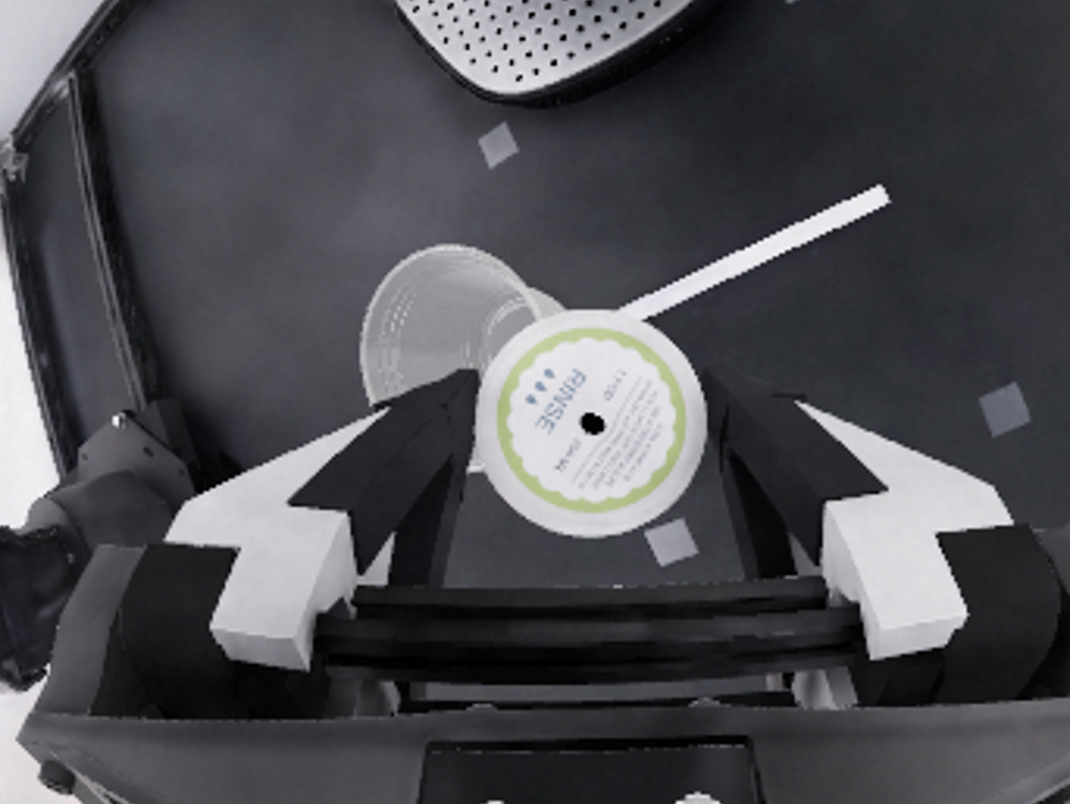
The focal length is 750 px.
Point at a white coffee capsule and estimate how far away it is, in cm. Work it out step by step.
Pixel: (596, 458)
Endpoints: (509, 503), (672, 341)
Size in the image = sqrt((672 - 509)^2 + (503 - 341)^2) = 230 px
Physical size: about 5.0 cm
Distance from the camera = focal length * physical size / size in the image = 750 * 5.0 / 230 = 16.3 cm
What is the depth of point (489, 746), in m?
0.061
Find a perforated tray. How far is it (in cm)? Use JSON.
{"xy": [502, 82], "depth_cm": 33.1}
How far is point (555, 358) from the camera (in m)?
0.164
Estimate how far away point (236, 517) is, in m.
0.086
